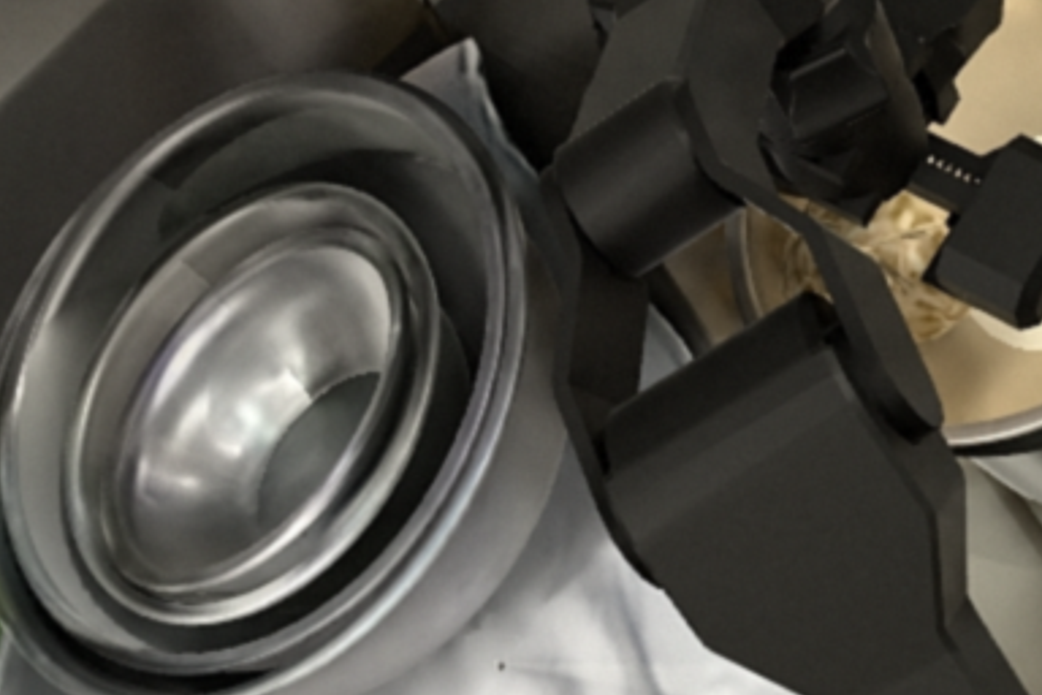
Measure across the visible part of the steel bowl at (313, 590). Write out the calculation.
Real size ≈ 17.6 cm
Edge pixels: (97, 578), (423, 252)
Size in the image = √((423 − 97)² + (578 − 252)²) = 461 px
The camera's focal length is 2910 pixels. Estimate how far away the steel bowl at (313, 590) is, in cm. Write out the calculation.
Distance from the camera = focal length × real size ÷ size in the image = 2910 × 17.6 ÷ 461 = 111.1 cm
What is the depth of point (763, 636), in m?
0.711
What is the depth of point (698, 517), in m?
0.703
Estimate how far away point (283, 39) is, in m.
1.223
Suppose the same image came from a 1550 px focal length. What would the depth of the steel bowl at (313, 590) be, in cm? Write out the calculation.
Distance from the camera = focal length × real size ÷ size in the image = 1550 × 17.6 ÷ 461 = 59.2 cm
